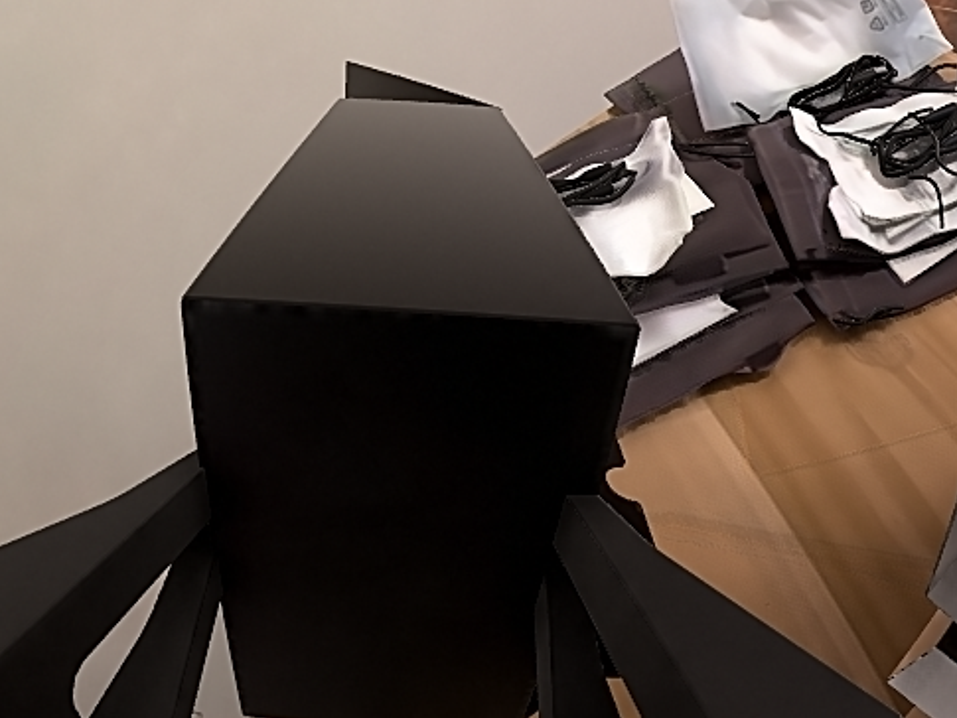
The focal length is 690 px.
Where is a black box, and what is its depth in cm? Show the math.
Position in the image: (393, 273)
Edge pixels: (193, 414), (627, 383)
Size in pixels = sqrt((627 - 193)**2 + (414 - 383)**2) = 435 px
Real size ~ 5.9 cm
Depth = focal length * real size / size in pixels = 690 * 5.9 / 435 = 9.4 cm
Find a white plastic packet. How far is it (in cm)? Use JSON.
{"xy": [750, 40], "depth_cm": 38.2}
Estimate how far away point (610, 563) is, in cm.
7.5
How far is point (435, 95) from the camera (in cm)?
28.6
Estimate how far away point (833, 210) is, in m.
0.296
